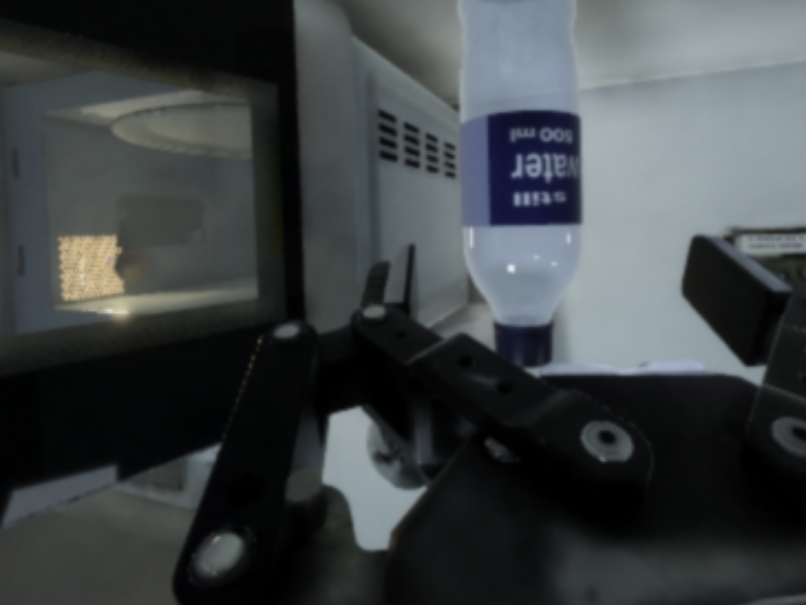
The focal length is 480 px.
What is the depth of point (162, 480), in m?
0.783
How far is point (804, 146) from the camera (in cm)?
45.5
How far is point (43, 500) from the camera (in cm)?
18.0
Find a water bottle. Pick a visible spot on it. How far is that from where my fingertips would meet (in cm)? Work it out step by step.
Where the fingertips would meet: pixel (543, 251), depth ≈ 16.4 cm
Water bottle: pixel (511, 246), depth ≈ 22.3 cm
Ahead = object depth - fingertip depth = 22.3 - 16.4 = 5.9 cm
Right of the fingertips ≈ 0.0 cm
Down from the fingertips ≈ -0.1 cm
Straight-line distance = sqrt(ahead^2 + right^2 + down^2) = sqrt(5.9^2 + 0.0^2 + (-0.1)^2) = 5.9 cm
